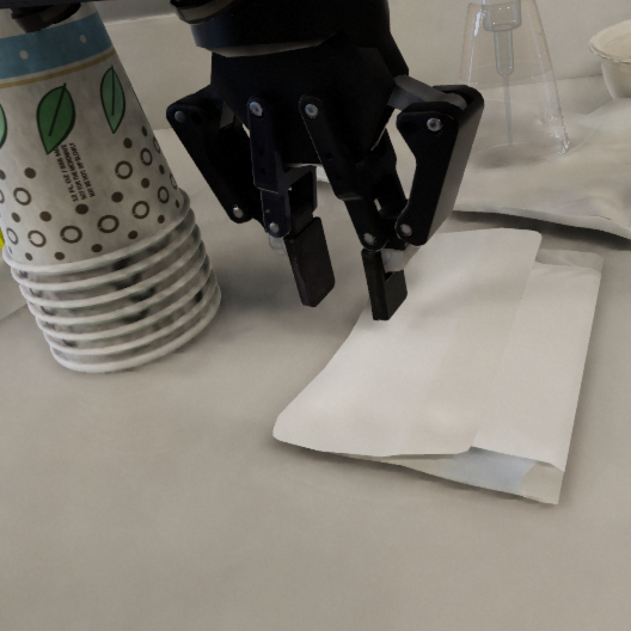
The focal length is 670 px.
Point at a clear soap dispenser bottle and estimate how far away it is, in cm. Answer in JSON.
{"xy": [504, 38], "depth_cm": 42.0}
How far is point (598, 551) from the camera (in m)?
0.211
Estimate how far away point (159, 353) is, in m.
0.329
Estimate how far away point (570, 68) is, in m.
0.625
